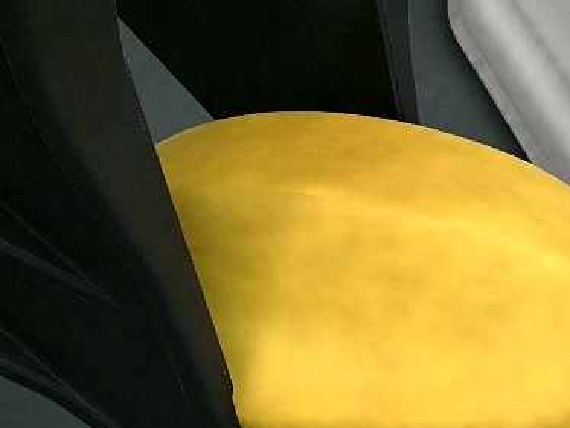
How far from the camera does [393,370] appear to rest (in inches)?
9.86

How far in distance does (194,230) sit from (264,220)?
0.011 m

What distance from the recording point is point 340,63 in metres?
0.284

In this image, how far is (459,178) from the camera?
10.06 inches

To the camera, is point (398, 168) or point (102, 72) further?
point (398, 168)

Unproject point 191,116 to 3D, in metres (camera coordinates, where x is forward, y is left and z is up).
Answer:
(0.470, 0.023, 0.024)

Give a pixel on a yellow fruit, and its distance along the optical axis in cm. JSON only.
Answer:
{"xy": [384, 250], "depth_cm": 24.8}

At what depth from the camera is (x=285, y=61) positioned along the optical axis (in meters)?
0.291

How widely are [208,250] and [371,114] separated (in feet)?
0.141

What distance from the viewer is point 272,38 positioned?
29.0 centimetres

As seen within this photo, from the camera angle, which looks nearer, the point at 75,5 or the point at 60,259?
the point at 75,5

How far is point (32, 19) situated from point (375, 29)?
0.081m

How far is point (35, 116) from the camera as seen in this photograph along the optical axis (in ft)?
0.717

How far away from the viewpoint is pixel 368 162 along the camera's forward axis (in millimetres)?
257

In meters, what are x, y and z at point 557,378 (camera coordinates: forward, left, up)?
(0.250, -0.036, -0.022)

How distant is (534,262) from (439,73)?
0.730 ft

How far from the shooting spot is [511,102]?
0.448m

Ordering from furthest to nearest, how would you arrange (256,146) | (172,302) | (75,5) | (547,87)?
1. (547,87)
2. (256,146)
3. (172,302)
4. (75,5)
